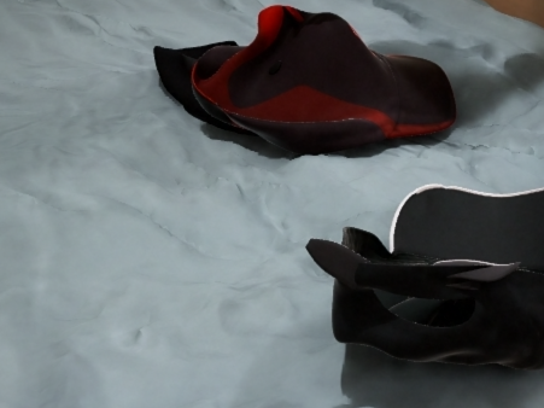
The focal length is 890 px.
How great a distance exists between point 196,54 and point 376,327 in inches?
22.93

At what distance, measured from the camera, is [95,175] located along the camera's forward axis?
31.40 inches

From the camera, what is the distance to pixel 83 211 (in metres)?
0.735

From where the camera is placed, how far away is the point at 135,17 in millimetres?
1253

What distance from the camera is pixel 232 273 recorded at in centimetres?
70.3

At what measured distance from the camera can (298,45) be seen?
90.4 centimetres

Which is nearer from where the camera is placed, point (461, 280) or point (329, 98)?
point (461, 280)

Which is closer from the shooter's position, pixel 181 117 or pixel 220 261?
pixel 220 261

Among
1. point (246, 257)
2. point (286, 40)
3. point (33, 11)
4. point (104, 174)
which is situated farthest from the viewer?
point (33, 11)

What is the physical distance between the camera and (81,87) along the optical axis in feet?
3.333

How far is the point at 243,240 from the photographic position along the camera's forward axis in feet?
2.485

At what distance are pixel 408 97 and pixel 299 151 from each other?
0.466 feet

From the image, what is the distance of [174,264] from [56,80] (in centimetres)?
41.5

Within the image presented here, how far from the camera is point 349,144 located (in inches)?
33.65

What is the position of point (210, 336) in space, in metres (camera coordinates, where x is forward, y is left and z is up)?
(0.619, 0.042, -0.091)

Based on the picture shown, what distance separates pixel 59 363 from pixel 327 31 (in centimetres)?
45.8

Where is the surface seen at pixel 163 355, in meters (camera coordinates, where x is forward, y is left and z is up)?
(0.586, 0.070, -0.099)
